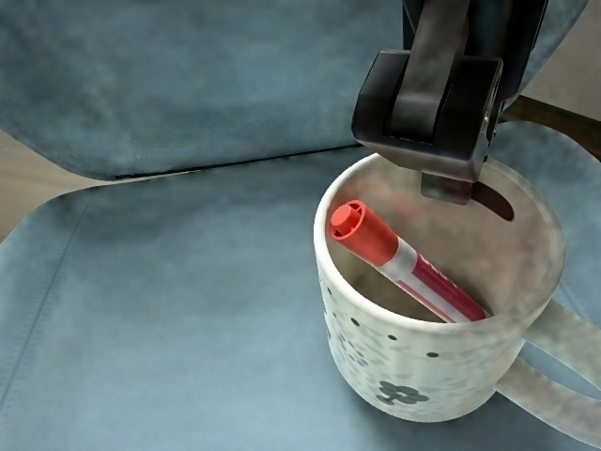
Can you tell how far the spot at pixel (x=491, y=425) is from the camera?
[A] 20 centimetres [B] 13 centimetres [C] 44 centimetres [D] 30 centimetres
A
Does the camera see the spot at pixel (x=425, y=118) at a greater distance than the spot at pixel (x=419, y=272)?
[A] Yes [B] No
B
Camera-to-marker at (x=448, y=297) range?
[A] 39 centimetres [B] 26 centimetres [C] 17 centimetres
C
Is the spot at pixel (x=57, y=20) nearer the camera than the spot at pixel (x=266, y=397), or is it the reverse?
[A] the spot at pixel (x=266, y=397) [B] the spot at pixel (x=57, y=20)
A
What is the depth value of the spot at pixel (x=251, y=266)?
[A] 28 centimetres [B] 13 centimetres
A
